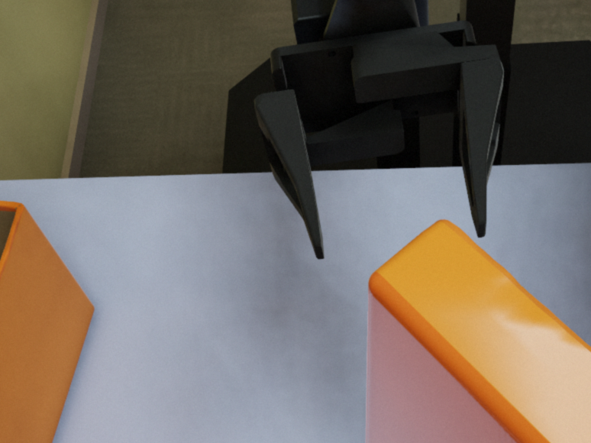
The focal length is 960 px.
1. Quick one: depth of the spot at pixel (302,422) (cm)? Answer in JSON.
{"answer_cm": 68.4}
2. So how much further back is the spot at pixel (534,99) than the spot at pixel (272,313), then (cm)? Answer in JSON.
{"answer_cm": 64.4}
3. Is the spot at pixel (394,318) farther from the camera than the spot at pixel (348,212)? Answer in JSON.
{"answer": false}
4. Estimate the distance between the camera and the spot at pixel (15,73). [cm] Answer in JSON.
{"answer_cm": 151.0}
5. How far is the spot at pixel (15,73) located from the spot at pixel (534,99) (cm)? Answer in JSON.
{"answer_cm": 79.4}
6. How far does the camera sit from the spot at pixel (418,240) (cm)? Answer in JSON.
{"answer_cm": 30.4}
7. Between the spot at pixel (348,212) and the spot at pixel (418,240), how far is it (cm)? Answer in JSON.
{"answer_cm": 46.8}
